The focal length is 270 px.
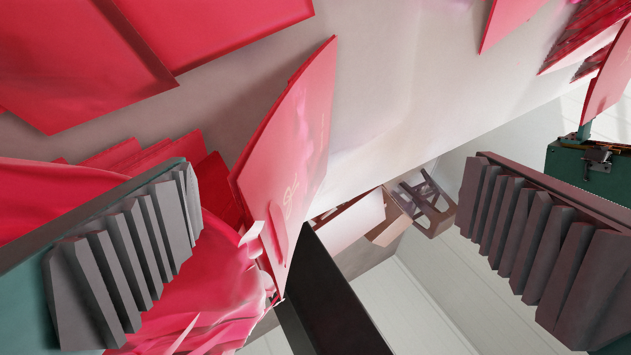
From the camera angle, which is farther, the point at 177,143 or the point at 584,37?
the point at 584,37

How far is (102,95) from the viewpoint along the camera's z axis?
0.117 metres

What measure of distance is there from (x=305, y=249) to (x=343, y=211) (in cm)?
47.8

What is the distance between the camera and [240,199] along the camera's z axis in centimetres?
11.7

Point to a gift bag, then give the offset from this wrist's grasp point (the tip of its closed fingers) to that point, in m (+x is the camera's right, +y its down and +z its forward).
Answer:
[255, 180], offset (-0.032, -0.003, 0.040)

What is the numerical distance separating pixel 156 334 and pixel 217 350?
0.061 m

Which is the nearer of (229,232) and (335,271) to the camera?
(229,232)

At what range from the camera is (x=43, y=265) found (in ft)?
0.125

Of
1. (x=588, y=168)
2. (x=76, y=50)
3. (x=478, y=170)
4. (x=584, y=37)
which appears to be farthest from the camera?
(x=588, y=168)

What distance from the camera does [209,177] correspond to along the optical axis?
198mm

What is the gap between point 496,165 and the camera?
0.068 m

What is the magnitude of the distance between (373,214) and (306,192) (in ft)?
3.525

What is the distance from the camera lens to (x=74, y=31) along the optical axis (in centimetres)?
9.7

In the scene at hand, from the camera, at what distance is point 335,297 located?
0.556 m

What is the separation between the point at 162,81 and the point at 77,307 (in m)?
0.102

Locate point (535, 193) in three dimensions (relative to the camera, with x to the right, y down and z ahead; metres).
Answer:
(0.045, 0.003, 0.055)

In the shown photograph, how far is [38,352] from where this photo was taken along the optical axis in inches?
1.48

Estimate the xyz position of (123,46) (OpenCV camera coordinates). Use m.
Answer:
(-0.074, -0.051, 0.103)
